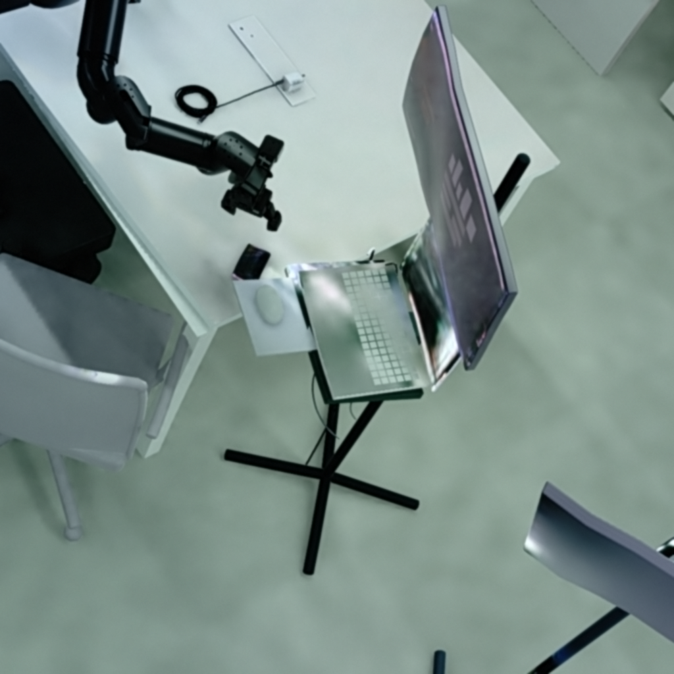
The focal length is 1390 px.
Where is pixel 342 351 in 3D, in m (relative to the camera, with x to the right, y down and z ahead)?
(0.012, 0.032, 3.021)

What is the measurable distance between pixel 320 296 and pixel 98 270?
40.67 inches

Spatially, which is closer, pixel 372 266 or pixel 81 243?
pixel 372 266

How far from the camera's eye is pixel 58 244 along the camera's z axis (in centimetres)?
367.9

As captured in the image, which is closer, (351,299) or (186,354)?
(351,299)

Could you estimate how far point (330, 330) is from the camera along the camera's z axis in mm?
3040

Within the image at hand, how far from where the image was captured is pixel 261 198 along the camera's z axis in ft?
10.110

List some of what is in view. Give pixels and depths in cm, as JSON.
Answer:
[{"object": "long white flat strip", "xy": [267, 54], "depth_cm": 363.7}, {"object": "mouse", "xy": [272, 299], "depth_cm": 302.3}, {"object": "laptop", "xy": [386, 340], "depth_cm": 306.8}]

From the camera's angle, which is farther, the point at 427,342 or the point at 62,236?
the point at 62,236

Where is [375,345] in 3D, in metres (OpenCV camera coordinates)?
(0.084, 0.019, 3.053)

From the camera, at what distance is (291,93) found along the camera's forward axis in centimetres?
359.2

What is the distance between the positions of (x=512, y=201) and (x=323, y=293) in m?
0.970

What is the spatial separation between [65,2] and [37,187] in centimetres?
77.5

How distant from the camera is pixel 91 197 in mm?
3791

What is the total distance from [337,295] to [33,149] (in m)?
1.177

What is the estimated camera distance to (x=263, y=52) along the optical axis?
11.935 feet

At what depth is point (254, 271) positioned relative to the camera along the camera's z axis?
3.246 m

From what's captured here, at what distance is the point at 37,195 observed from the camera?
374.0cm
